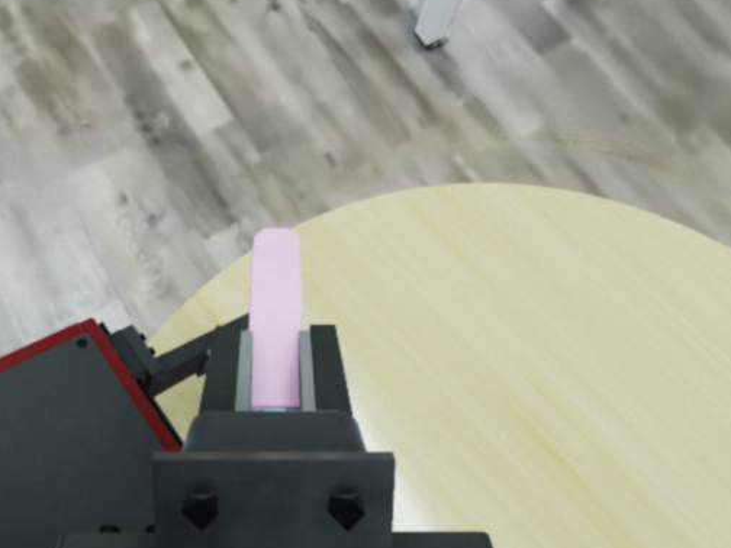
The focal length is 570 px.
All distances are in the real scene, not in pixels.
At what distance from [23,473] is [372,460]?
0.190 m

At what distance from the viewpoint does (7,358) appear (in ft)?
0.693

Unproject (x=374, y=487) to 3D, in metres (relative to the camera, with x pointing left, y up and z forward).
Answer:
(0.000, -0.025, 0.064)

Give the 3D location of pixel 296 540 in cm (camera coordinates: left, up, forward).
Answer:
(0.8, -3.1, 6.3)

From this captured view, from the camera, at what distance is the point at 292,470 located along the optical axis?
0.062 metres

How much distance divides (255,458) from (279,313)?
9.1 cm

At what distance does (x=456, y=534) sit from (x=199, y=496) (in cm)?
5.3

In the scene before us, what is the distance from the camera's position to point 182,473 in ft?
0.196

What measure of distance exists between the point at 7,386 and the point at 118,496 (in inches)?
2.46

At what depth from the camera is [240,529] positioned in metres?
0.062

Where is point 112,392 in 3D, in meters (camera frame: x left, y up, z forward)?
(0.108, -0.052, 0.224)

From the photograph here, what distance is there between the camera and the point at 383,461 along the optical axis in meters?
0.063

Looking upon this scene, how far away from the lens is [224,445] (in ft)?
0.219

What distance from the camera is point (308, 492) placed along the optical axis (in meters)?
0.062

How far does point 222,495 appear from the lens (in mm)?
61

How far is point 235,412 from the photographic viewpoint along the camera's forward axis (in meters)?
0.077
